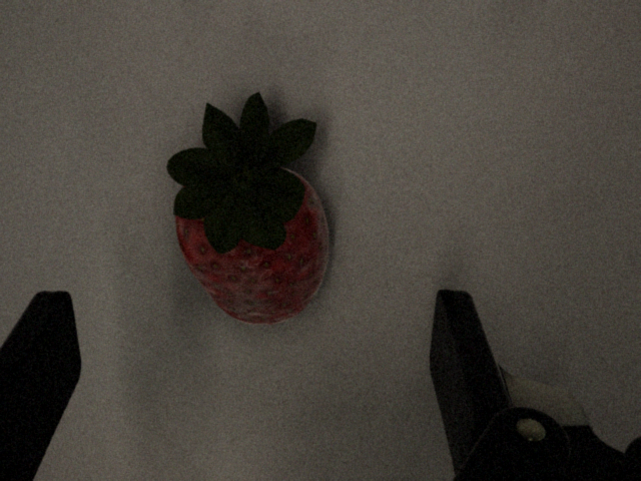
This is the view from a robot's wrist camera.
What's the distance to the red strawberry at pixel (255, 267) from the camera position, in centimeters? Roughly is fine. Roughly 19 centimeters from the viewpoint.
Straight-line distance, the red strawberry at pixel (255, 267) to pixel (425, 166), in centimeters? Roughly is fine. 6 centimeters or so.
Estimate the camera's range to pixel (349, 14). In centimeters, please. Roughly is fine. Maybe 19 centimeters.
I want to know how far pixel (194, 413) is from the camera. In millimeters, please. Maybe 256 millimeters.
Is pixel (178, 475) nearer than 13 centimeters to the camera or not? No
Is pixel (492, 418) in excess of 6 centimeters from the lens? Yes
